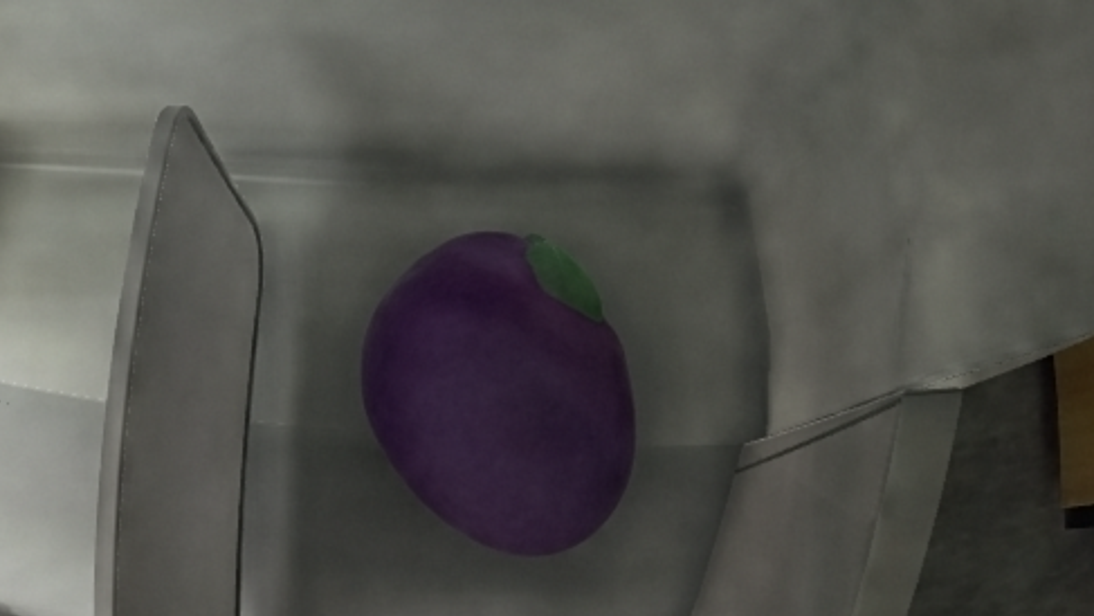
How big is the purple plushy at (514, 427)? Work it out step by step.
Physical span ≈ 7.6 cm
Endpoints: (433, 248), (569, 548)
Apparent span = √((569 − 433)² + (548 − 248)²) = 329 px
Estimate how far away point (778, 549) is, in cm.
14.7
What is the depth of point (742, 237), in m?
0.225
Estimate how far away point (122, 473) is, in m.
0.104
